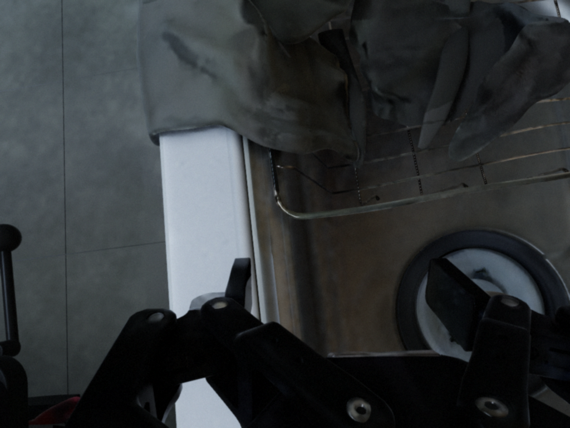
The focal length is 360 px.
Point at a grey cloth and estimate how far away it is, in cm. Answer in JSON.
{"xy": [296, 101], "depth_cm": 27.5}
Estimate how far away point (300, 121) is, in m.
0.273
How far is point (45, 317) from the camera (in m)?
1.131
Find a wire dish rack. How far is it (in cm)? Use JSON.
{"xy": [402, 203], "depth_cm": 24.3}
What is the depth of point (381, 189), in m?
0.432
